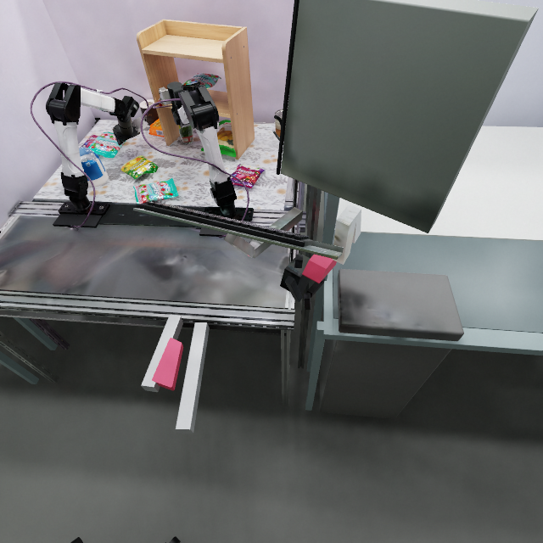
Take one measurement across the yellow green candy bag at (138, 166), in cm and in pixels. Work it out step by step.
Real size ≈ 13.9 cm
Endpoints: (123, 172), (152, 162)
Size in pixels = √((152 - 123)² + (172 - 162)²) = 31 px
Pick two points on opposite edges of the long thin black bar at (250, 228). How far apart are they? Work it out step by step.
Real size ≈ 37.5 cm
Endpoints: (147, 204), (312, 243)
Size in pixels = √((312 - 147)² + (243 - 204)²) = 170 px
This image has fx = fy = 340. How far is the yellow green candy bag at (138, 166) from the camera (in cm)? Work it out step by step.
Depth = focal length × real size / size in pixels = 340 × 13.9 / 31 = 152.5 cm
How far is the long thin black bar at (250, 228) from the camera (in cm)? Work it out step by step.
Depth = focal length × real size / size in pixels = 340 × 37.5 / 170 = 75.0 cm
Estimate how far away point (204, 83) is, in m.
1.487
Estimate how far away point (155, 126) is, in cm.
177.7
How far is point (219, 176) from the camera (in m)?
1.236
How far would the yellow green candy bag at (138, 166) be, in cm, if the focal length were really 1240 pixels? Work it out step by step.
Depth = focal length × real size / size in pixels = 1240 × 13.9 / 31 = 556.0 cm
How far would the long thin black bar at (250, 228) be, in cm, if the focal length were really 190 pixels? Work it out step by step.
Depth = focal length × real size / size in pixels = 190 × 37.5 / 170 = 41.9 cm
